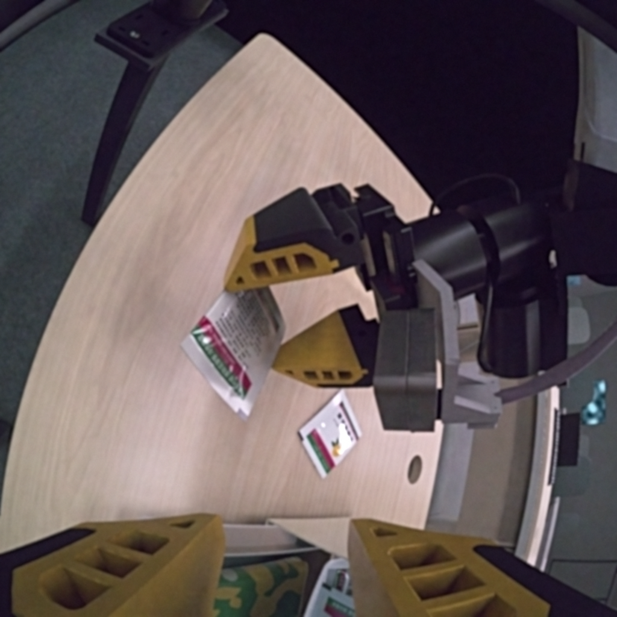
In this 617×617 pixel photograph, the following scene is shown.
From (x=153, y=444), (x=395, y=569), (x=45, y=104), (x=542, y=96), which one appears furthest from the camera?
(x=542, y=96)

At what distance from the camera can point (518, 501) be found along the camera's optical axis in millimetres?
1122

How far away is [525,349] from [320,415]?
21.8 cm

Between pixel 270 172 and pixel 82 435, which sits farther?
pixel 270 172

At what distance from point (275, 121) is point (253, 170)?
0.315ft

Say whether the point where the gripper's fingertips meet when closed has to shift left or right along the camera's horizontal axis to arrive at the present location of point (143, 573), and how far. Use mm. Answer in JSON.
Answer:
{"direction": "left", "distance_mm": 21}

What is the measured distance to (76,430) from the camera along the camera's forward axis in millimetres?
176

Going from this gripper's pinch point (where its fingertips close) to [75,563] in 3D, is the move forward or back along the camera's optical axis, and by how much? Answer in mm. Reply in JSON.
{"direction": "back", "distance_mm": 40}

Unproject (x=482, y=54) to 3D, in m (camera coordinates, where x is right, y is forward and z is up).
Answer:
(0.673, 0.832, 0.980)

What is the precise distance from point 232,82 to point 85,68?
0.985 meters

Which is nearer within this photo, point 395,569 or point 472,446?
point 395,569

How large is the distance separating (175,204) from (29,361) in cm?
70.6

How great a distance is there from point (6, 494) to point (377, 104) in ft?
5.261

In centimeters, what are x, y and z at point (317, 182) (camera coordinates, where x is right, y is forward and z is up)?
(1.2, 39.5, 16.3)

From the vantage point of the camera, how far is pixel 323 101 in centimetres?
44.2

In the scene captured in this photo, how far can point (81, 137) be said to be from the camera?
72.2cm

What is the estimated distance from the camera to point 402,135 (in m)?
1.347

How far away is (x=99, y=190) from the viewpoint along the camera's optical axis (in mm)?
583

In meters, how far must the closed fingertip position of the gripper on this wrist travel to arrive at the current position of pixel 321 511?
0.295

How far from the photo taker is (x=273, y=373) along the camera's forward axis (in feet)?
0.998

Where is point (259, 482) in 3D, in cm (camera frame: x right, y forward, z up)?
(-4.6, 27.0, -16.5)

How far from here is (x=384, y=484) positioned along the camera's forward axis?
39.4 centimetres

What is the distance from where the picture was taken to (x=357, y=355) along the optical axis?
202 millimetres

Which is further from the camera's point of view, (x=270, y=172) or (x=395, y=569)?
(x=270, y=172)

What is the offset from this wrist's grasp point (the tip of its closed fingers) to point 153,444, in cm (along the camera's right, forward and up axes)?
(-11.4, 14.2, -4.6)

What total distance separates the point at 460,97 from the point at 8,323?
69.25 inches

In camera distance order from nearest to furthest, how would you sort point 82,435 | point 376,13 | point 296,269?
point 296,269 → point 82,435 → point 376,13
